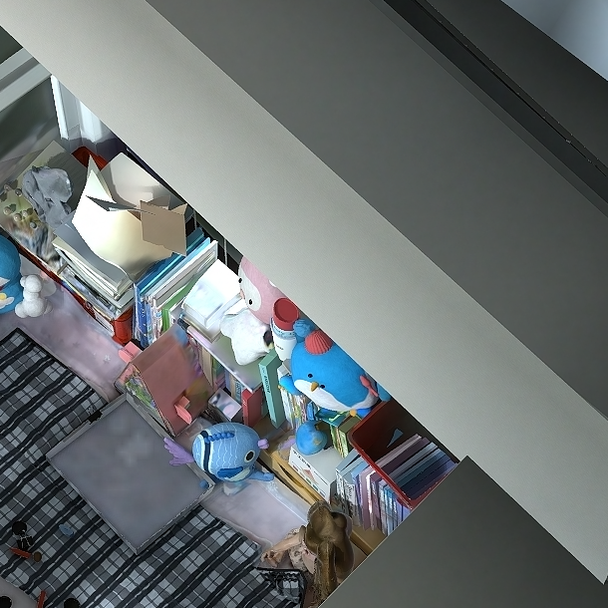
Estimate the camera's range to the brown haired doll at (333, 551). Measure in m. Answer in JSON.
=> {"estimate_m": 4.12}
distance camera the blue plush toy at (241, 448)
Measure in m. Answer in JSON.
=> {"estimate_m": 4.25}
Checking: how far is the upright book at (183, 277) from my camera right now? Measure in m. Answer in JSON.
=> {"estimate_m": 4.30}
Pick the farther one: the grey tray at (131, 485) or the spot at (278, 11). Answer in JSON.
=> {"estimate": "grey tray at (131, 485)"}
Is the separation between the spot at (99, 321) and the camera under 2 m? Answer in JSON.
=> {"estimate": false}
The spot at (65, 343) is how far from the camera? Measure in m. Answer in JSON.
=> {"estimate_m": 4.54}
